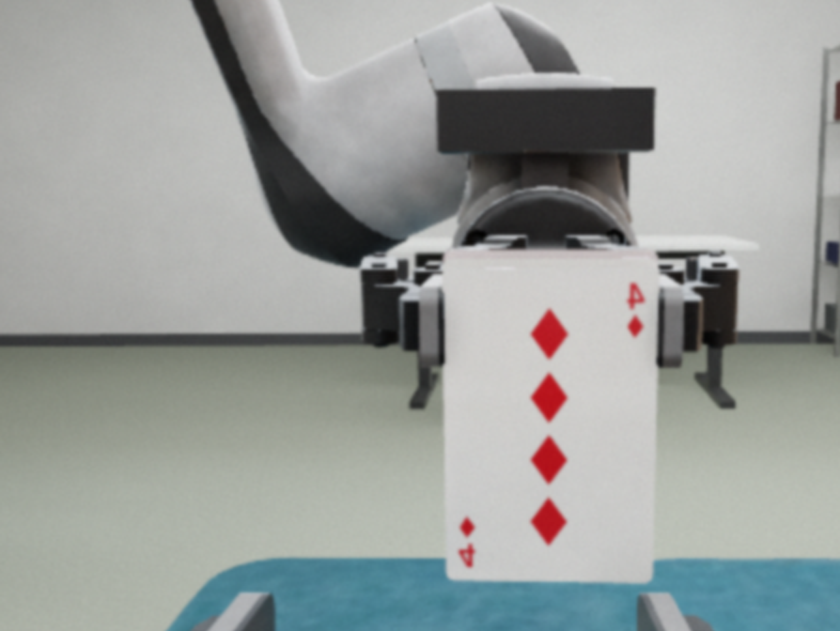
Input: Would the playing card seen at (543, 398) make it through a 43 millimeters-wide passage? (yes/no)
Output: no
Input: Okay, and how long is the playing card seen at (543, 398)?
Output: 87 millimeters
